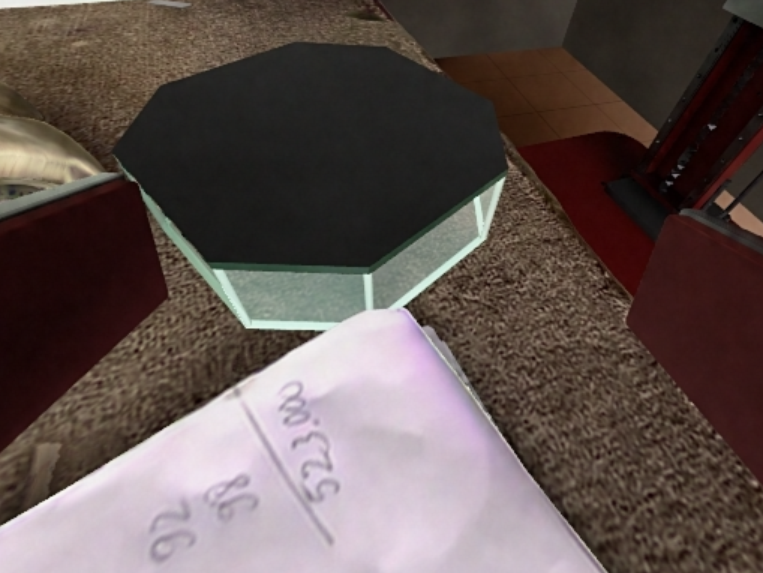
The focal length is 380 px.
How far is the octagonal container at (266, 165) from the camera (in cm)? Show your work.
True size ≈ 13.2 cm
Edge pixels: (166, 233), (497, 125)
Apparent size = √((497 - 166)² + (233 - 125)²) = 348 px
Depth = focal length · true size / apparent size = 380 · 13.2 / 348 = 14.4 cm
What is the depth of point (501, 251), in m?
0.17
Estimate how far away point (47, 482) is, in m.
0.11
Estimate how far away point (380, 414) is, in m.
0.12
